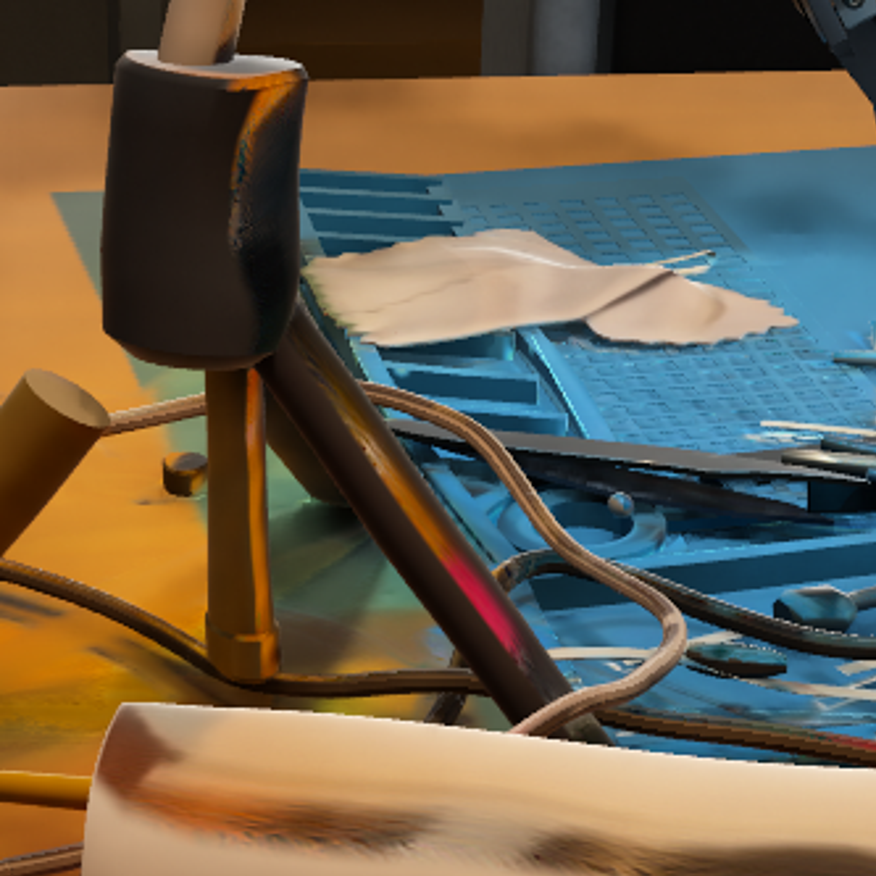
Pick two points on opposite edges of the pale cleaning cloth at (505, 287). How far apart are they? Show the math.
Physical span ≈ 9.8 cm
Edge pixels: (310, 289), (712, 285)
Apparent span = √((712 − 310)² + (289 − 285)²) = 402 px
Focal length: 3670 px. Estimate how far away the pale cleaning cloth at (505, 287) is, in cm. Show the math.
Depth = focal length × physical span ÷ apparent span = 3670 × 9.8 ÷ 402 = 89.5 cm
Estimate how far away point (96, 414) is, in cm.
65.0
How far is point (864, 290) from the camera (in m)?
0.899
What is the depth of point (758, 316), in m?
0.874
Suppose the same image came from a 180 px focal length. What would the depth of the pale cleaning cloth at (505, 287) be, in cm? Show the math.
Depth = focal length × physical span ÷ apparent span = 180 × 9.8 ÷ 402 = 4.4 cm
